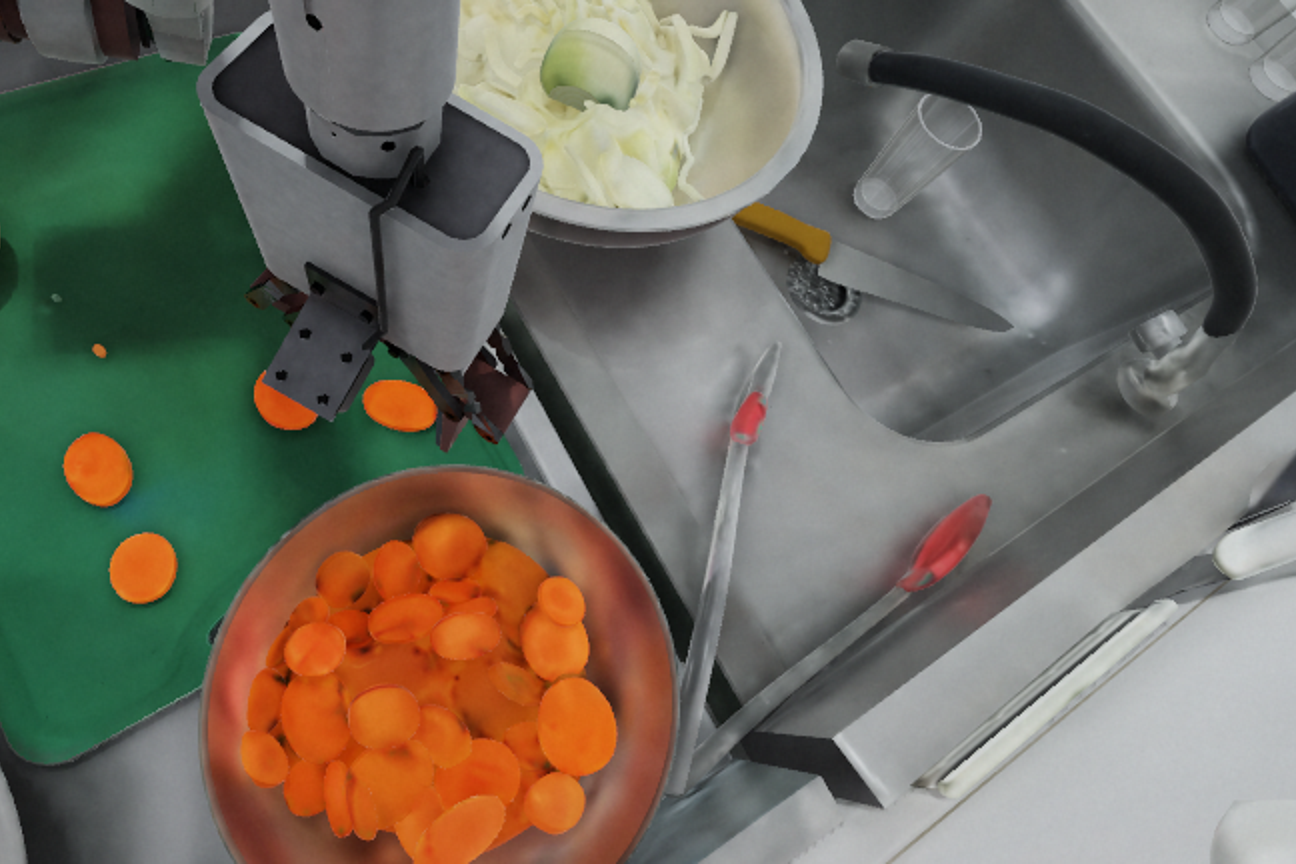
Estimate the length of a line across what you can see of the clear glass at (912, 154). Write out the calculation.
Real span ≈ 6.5 cm
Edge pixels: (894, 136), (935, 177)
Span in pixels = sqrt((935 - 894)^2 + (177 - 136)^2) = 58 px
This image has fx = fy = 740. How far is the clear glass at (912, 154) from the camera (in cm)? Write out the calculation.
Depth = focal length * real span / span in pixels = 740 * 6.5 / 58 = 82.9 cm
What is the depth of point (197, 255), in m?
0.494
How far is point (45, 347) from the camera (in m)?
0.455
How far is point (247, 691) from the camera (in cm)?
37.3
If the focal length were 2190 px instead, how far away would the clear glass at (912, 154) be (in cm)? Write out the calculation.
Depth = focal length * real span / span in pixels = 2190 * 6.5 / 58 = 245.4 cm
